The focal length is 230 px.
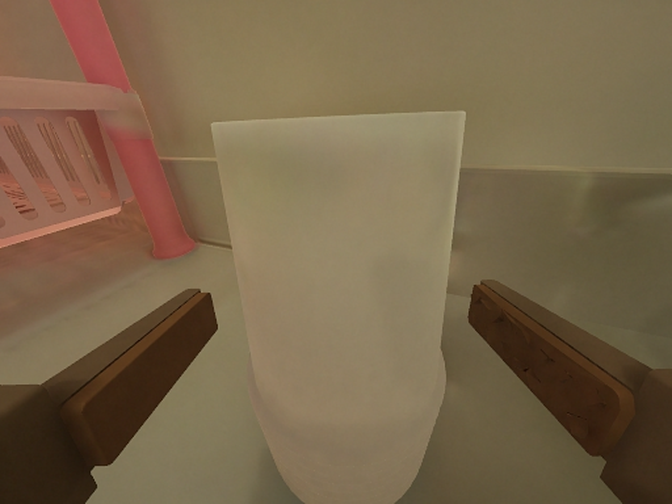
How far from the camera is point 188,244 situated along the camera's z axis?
9.84 inches

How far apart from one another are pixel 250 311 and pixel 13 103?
216mm

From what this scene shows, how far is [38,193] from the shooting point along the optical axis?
0.536 ft

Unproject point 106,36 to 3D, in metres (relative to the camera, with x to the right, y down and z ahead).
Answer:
(-0.168, -0.158, 0.171)

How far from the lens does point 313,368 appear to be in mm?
48

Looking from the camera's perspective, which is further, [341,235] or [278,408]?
[278,408]

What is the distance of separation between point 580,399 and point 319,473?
0.205ft

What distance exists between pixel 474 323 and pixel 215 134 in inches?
2.94

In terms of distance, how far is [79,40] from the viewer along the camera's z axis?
0.532 ft

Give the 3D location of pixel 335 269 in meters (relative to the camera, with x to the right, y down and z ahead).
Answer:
(0.000, 0.003, 0.038)

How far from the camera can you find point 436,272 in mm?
46

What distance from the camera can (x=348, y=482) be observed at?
6.3cm

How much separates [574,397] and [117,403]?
0.238 feet

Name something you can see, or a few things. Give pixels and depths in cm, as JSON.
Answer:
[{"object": "pink basket rack", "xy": [87, 32], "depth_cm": 16.2}]

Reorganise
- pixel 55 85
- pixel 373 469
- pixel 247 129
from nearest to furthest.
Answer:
pixel 247 129 → pixel 373 469 → pixel 55 85

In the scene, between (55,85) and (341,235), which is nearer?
(341,235)

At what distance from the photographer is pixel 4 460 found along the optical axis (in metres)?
0.03

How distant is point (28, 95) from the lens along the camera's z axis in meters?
0.14
